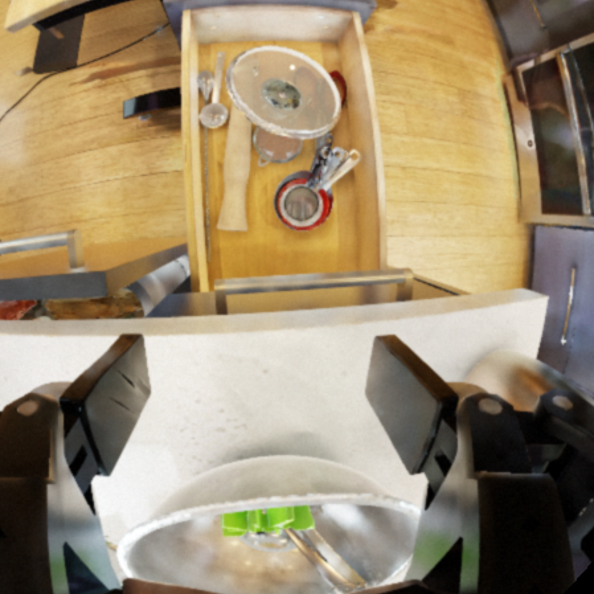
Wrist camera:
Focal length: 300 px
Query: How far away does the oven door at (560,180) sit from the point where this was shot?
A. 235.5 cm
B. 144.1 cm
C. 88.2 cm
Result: C
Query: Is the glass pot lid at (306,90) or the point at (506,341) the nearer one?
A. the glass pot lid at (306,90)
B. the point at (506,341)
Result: B
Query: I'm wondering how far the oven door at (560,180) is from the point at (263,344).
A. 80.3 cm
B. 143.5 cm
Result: B
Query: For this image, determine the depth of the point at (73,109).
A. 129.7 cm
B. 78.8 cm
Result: B
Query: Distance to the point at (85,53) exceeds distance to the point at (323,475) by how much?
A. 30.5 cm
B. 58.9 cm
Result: B
